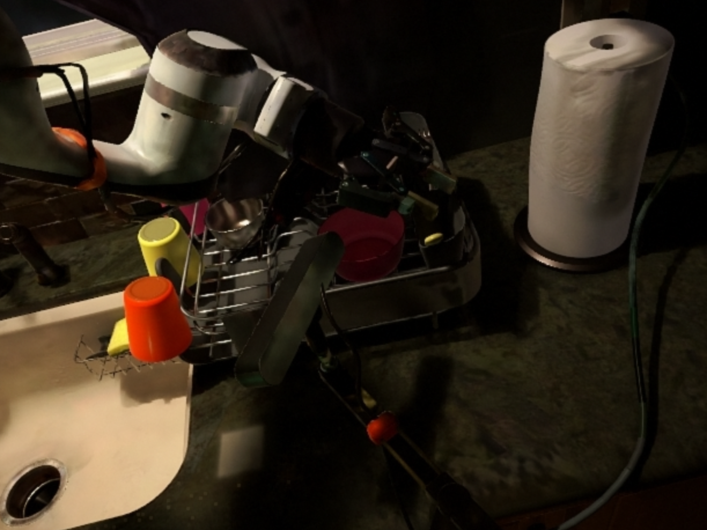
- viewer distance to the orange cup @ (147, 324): 25 in
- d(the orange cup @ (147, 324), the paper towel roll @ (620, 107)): 23 in
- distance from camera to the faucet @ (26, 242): 35 in
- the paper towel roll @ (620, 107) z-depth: 23 in
